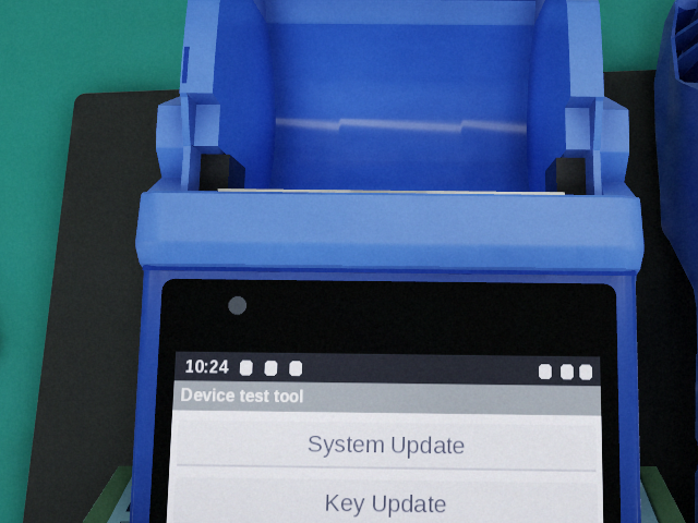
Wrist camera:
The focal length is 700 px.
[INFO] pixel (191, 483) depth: 11.4 cm
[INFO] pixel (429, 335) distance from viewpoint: 11.2 cm
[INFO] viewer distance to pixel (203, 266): 11.7 cm
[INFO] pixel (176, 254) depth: 11.6 cm
